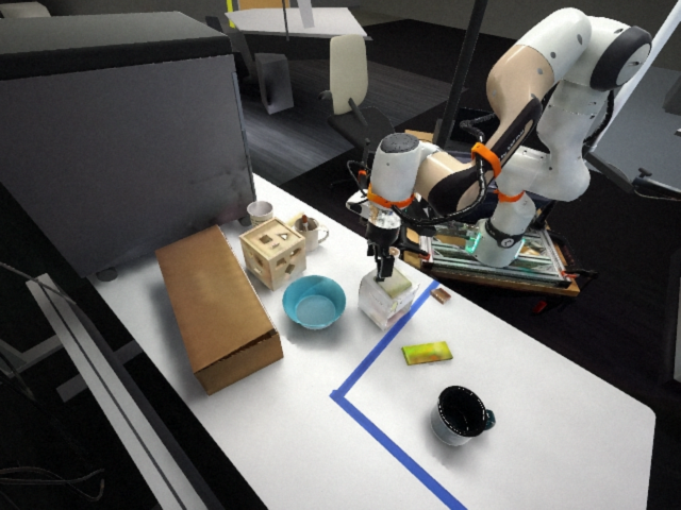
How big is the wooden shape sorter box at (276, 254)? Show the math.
Physical span ≈ 20.2 cm
Edge pixels: (256, 226), (293, 278)
Span in pixels = √((293 - 256)² + (278 - 226)²) = 64 px
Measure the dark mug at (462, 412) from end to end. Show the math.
Physical span ≈ 12.5 cm
Edge pixels: (438, 436), (478, 398)
Span in pixels = √((478 - 438)² + (436 - 398)²) = 55 px
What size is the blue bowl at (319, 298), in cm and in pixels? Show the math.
Physical span ≈ 16.7 cm
Edge pixels: (294, 320), (334, 281)
Span in pixels = √((334 - 294)² + (320 - 281)²) = 56 px
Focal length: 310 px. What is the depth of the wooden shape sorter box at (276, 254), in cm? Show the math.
Depth = focal length · physical span / span in pixels = 310 · 20.2 / 64 = 97.8 cm
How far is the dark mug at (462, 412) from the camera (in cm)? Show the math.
Depth = focal length · physical span / span in pixels = 310 · 12.5 / 55 = 70.5 cm
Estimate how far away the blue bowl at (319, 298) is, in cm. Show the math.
Depth = focal length · physical span / span in pixels = 310 · 16.7 / 56 = 92.4 cm
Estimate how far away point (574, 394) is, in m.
0.80
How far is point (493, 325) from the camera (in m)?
0.93
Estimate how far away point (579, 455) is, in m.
0.70
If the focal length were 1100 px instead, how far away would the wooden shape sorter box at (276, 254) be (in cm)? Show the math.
Depth = focal length · physical span / span in pixels = 1100 · 20.2 / 64 = 347.2 cm
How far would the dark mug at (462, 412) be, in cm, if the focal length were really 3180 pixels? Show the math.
Depth = focal length · physical span / span in pixels = 3180 · 12.5 / 55 = 722.7 cm
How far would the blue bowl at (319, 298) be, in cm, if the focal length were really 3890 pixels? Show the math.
Depth = focal length · physical span / span in pixels = 3890 · 16.7 / 56 = 1160.1 cm
